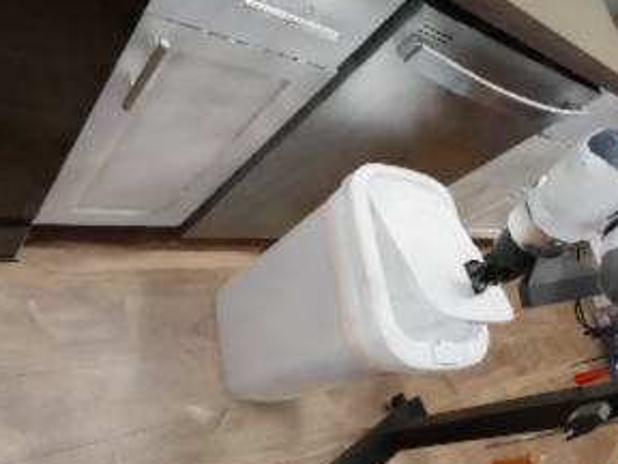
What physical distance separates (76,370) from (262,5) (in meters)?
0.820

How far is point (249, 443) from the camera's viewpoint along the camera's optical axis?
1183 millimetres

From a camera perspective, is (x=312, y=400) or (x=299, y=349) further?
(x=312, y=400)

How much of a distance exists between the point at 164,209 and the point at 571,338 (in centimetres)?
212.8

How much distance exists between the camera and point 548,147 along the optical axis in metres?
1.247

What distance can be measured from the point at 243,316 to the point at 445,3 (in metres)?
0.755

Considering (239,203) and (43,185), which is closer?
(43,185)

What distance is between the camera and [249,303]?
3.708 feet

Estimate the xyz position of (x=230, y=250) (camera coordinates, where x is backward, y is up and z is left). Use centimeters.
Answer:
(-137.8, -5.5, 20.8)

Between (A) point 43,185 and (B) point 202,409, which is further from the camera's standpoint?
(B) point 202,409

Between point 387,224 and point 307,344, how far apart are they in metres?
0.280

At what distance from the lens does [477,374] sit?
1.814 meters

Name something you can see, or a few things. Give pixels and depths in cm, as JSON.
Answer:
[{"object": "white bin", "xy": [398, 316], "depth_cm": 111.6}]

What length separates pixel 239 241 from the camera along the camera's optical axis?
55.38 inches

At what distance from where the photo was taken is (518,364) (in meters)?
2.005

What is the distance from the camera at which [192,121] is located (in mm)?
807

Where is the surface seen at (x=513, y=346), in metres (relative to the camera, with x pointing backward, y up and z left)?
(-2.035, -0.485, -0.858)

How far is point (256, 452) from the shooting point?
118.4cm
